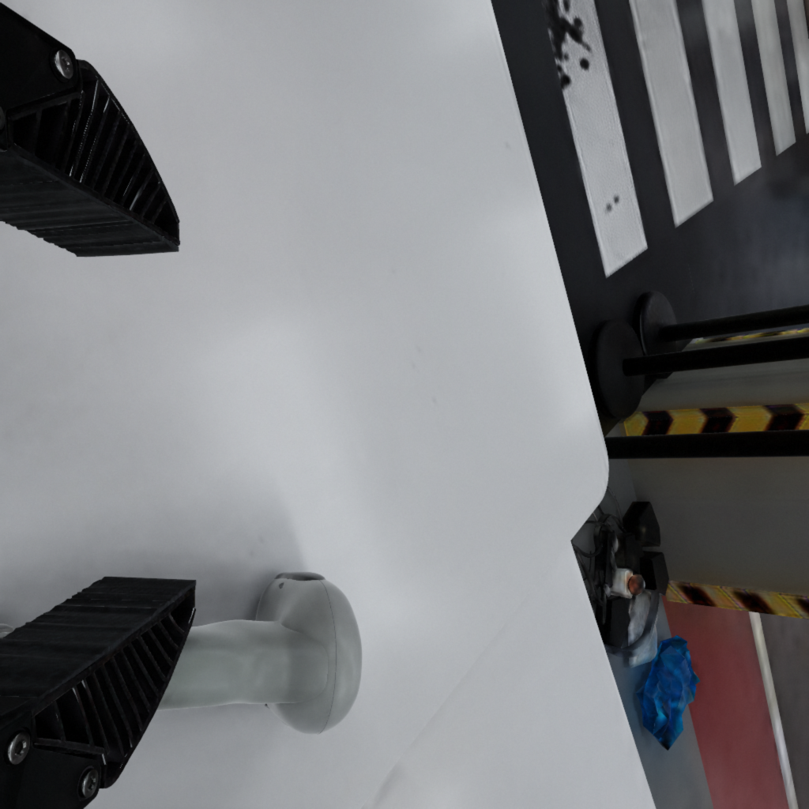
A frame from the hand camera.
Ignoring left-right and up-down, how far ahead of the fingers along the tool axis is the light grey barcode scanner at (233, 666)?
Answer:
Close to 77mm.
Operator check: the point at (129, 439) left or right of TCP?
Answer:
I'd say left.
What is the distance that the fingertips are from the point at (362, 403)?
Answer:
I estimate 239mm.
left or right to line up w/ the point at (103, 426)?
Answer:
Confirmed: left.
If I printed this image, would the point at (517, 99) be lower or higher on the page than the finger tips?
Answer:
The point at (517, 99) is higher in the image.
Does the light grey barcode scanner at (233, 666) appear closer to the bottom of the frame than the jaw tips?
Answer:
Yes.
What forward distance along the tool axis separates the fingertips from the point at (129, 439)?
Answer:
Roughly 112mm ahead of the tips.
